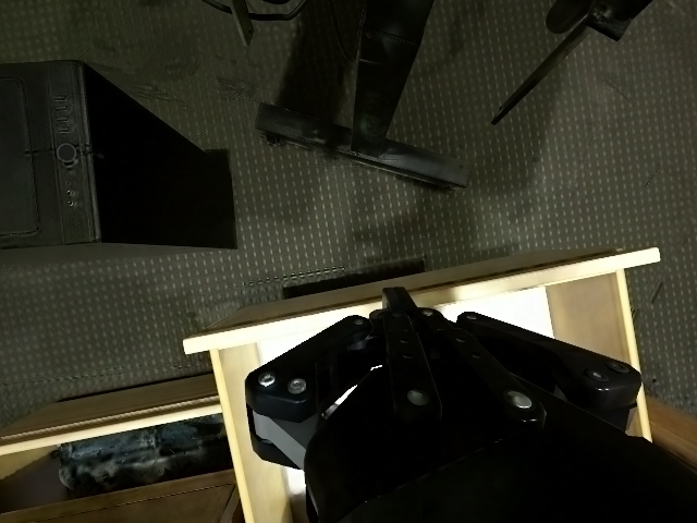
### Okay, how far behind the black box at pixel (89,198) does the point at (538,195) sit?
A: 48 centimetres B: 85 centimetres C: 150 centimetres
A

### What's the camera depth reading for the point at (665,203)?
A: 173 centimetres B: 84 centimetres
B

### Does the point at (222,123) lie beyond 150 centimetres of the camera?
A: No B: Yes
A

### Depth estimate for the point at (608,318), please.
A: 40 centimetres B: 130 centimetres C: 72 centimetres D: 235 centimetres
A

### Along the viewing direction, how far away is the point at (388,231)?
A: 179 centimetres B: 82 centimetres
B

### Of the point at (634,2) and the point at (528,32), which sits deeper in the scene?
A: the point at (528,32) B: the point at (634,2)
A

